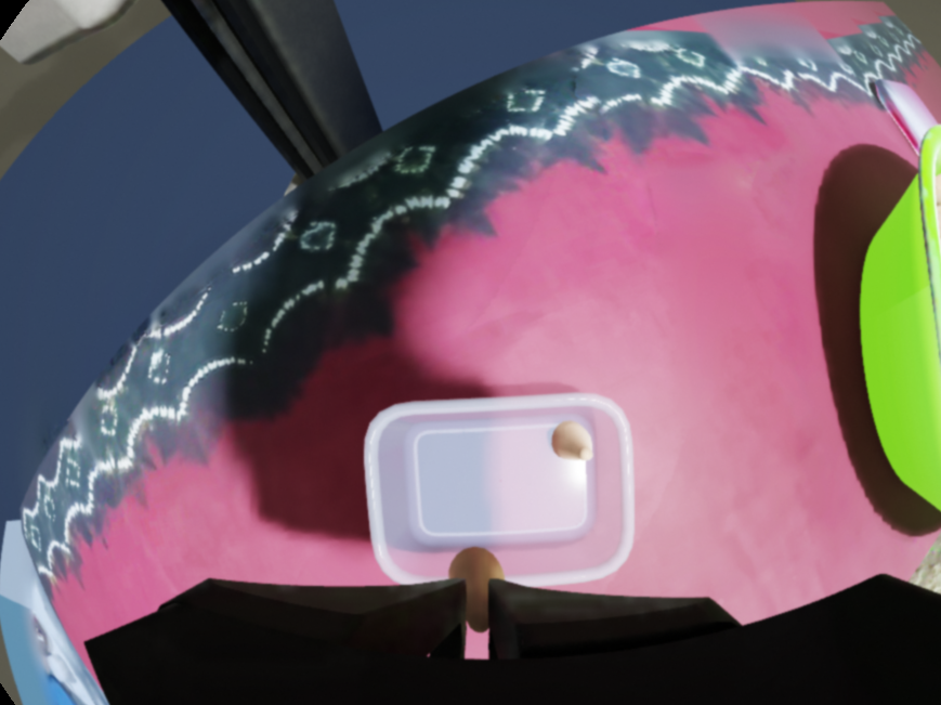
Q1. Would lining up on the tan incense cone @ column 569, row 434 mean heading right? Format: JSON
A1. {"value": true}

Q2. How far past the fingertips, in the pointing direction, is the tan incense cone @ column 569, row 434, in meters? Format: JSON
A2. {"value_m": 0.074}

